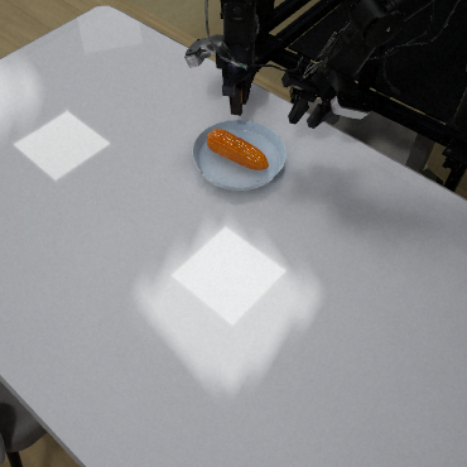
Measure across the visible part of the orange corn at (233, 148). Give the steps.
Real size ≈ 13.3 cm
Edges: (207, 135), (268, 166)
Size in the image = sqrt((268 - 207)^2 + (166 - 135)^2) = 68 px
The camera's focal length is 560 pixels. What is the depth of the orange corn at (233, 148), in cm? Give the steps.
Depth = focal length * real size / size in the image = 560 * 13.3 / 68 = 109.5 cm
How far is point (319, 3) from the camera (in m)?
1.485
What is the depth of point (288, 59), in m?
1.385
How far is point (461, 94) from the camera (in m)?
1.302
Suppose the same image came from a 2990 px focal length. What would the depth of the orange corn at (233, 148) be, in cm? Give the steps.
Depth = focal length * real size / size in the image = 2990 * 13.3 / 68 = 584.8 cm
